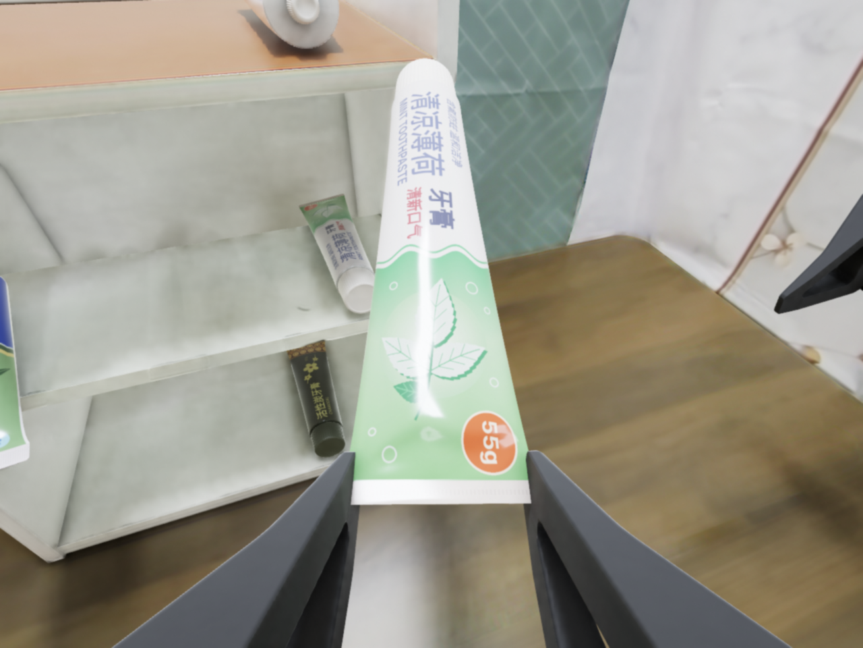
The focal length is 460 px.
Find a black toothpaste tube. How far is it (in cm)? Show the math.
Location: (317, 381)
Endpoints: (298, 394), (332, 384)
Size in pixels = √((332 - 298)² + (394 - 384)²) = 35 px
Real size ≈ 3.3 cm
Depth = focal length · real size / size in pixels = 460 · 3.3 / 35 = 43.4 cm
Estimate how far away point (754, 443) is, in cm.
43.8
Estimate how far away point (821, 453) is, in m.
0.430
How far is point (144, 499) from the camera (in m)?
0.373
